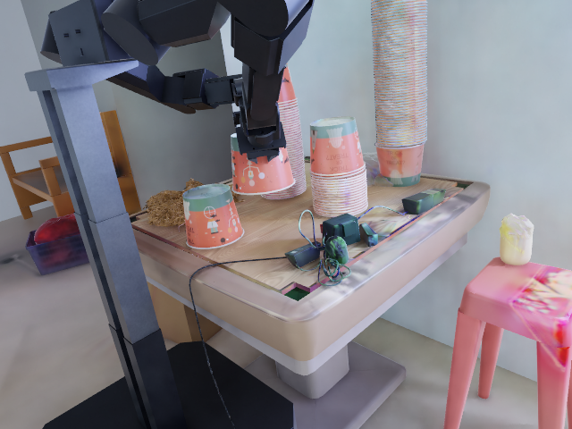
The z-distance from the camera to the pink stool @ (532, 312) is 1.017m.
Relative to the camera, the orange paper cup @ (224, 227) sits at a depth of 1.125m.
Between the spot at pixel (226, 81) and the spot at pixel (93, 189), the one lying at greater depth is the spot at pixel (226, 81).
